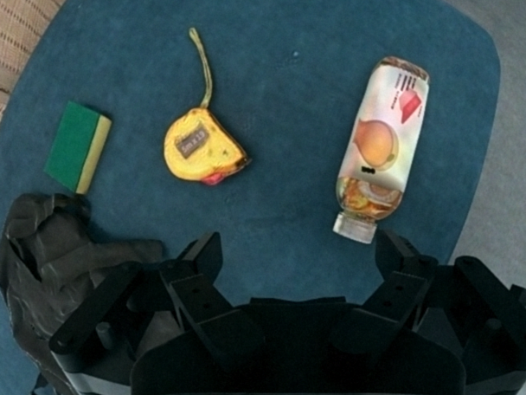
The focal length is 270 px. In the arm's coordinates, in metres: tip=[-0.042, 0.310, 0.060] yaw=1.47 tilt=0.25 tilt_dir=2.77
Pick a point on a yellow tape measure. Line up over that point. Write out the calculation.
Yellow tape measure: pixel (212, 151)
Going straight down, the gripper lands at: (290, 219)
Gap right in the picture ≈ -0.073 m
Gap up in the picture ≈ 0.067 m
Picture right, in the arm's axes = (cos(yaw), sin(yaw)) = (cos(1.47), sin(1.47)) = (0.101, 0.995)
Picture up, in the arm's axes = (-sin(yaw), cos(yaw)) = (-0.995, 0.101)
Move = gap right × picture right + gap up × picture up = -0.073 × (0.101, 0.995) + 0.067 × (-0.995, 0.101) = (-0.074, -0.066) m
Target = tip + move = (-0.042, 0.310) + (-0.074, -0.066) = (-0.116, 0.244) m
Length of the move = √((-0.074)² + (-0.066)²) = 0.099 m
Lined up before the move (within 0.02 m)? 0.099 ≥ 0.02, so no
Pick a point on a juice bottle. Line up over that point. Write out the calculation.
Juice bottle: pixel (385, 112)
Going straight down, the gripper lands at: (290, 219)
Gap right in the picture ≈ 0.086 m
Gap up in the picture ≈ 0.098 m
Picture right, in the arm's axes = (cos(yaw), sin(yaw)) = (cos(1.47), sin(1.47)) = (0.101, 0.995)
Picture up, in the arm's axes = (-sin(yaw), cos(yaw)) = (-0.995, 0.101)
Move = gap right × picture right + gap up × picture up = 0.086 × (0.101, 0.995) + 0.098 × (-0.995, 0.101) = (-0.089, 0.095) m
Target = tip + move = (-0.042, 0.310) + (-0.089, 0.095) = (-0.131, 0.405) m
Length of the move = √((-0.089)² + 0.095²) = 0.130 m
Lined up before the move (within 0.02 m)? 0.130 ≥ 0.02, so no
